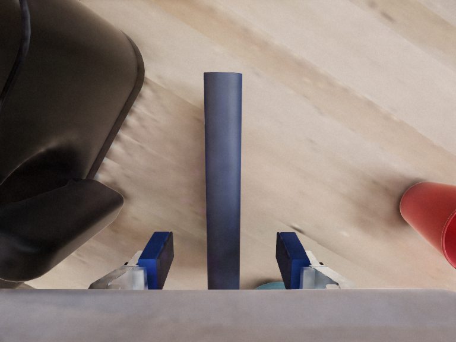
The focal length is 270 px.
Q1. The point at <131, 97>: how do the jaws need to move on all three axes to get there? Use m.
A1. left by 0.091 meters, up by 0.098 meters and forward by 0.108 meters

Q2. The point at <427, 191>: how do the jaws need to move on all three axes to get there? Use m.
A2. right by 0.205 meters, up by 0.005 meters and forward by 0.101 meters

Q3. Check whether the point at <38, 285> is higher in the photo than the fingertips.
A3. no

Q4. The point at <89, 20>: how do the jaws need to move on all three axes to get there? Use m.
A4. left by 0.087 meters, up by 0.142 meters and forward by 0.029 meters

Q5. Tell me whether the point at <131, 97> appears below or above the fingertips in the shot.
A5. above

